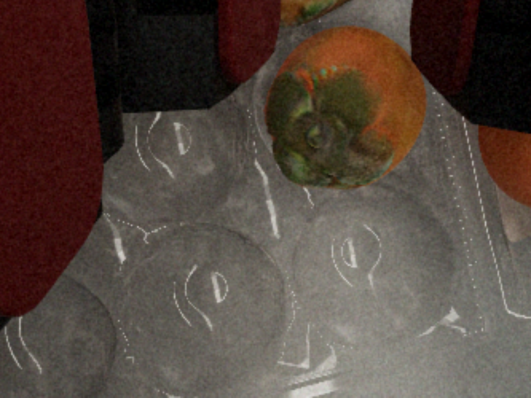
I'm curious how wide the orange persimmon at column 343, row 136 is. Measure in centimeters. 4.1
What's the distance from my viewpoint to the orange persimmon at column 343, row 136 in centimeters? 16.7
